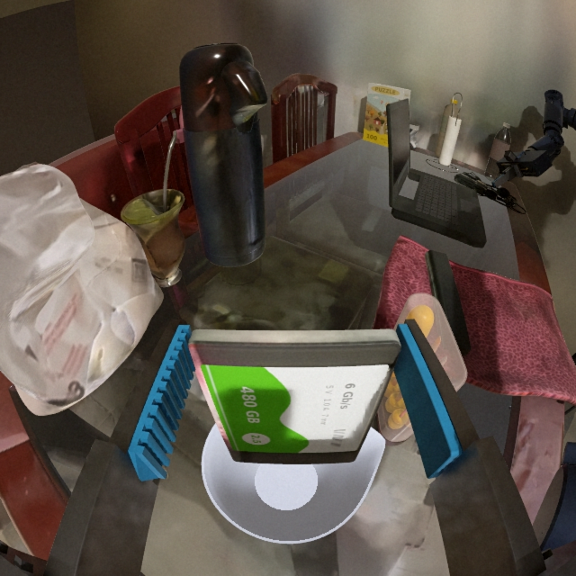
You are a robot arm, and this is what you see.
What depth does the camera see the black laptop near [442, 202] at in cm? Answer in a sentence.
Seen from the camera, the black laptop near [442, 202] lies at a depth of 61.9 cm.
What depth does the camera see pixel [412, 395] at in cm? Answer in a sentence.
Seen from the camera, pixel [412, 395] lies at a depth of 7.4 cm.
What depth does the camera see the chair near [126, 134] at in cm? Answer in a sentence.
Seen from the camera, the chair near [126, 134] lies at a depth of 44.7 cm.
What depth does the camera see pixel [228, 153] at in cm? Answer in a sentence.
Seen from the camera, pixel [228, 153] lies at a depth of 33.4 cm.
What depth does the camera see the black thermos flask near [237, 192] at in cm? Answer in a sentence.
Seen from the camera, the black thermos flask near [237, 192] lies at a depth of 37.5 cm.
